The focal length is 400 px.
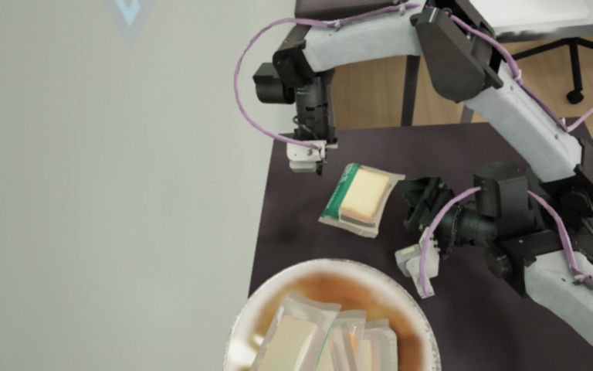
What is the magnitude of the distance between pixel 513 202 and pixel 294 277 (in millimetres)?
325

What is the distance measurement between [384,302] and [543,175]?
0.990 feet

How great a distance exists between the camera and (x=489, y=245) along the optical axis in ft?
1.709

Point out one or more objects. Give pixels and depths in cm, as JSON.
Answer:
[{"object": "wrapped bread pack", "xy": [364, 195], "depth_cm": 75.8}, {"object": "office chair", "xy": [573, 99], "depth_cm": 175.6}]

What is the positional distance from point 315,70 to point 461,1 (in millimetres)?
218

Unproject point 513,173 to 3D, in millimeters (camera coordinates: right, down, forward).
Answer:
(283, -16, 515)

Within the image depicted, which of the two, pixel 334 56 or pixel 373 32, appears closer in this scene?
pixel 373 32

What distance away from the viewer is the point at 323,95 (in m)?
0.674

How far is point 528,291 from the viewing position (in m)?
0.471

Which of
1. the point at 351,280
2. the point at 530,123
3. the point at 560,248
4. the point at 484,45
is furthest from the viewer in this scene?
the point at 351,280

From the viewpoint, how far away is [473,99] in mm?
528

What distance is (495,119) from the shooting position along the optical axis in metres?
0.550

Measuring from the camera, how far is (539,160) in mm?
573

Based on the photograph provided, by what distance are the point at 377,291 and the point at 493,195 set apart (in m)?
0.215

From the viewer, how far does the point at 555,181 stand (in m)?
0.584

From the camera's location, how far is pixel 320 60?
59.1cm

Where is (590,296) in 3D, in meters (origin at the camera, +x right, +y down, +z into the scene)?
(0.289, 0.109, 0.389)

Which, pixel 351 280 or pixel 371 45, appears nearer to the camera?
pixel 371 45
